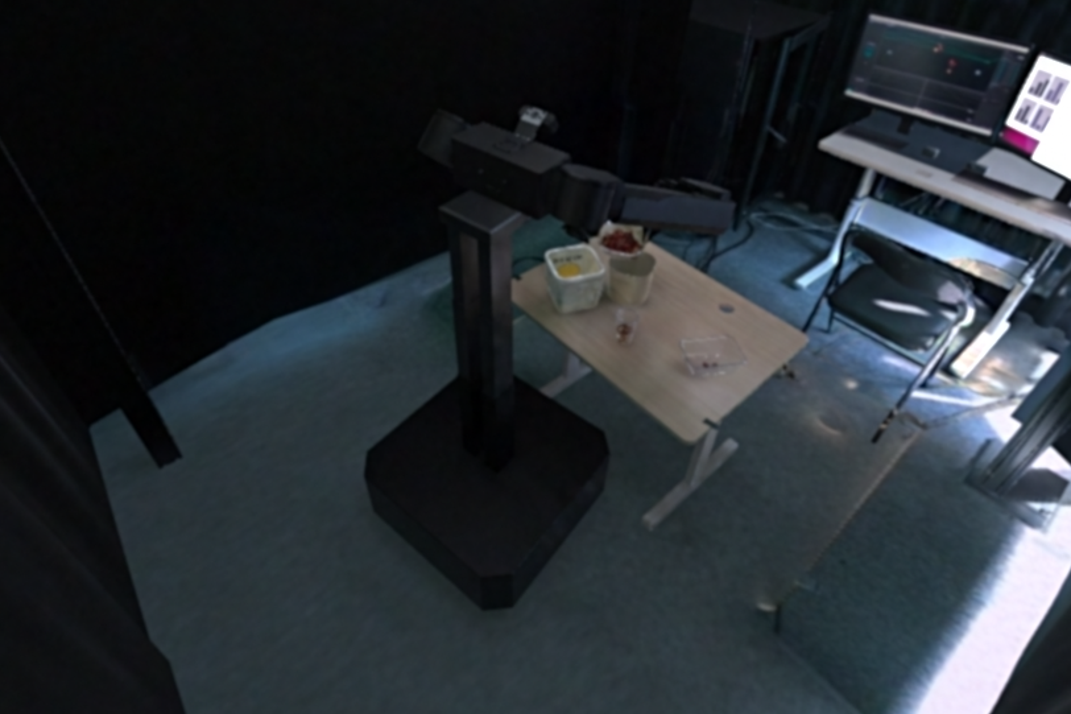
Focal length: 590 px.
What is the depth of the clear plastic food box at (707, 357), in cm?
167.2
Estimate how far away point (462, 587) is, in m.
1.716
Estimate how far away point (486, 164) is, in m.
1.301
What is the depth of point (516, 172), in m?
1.253
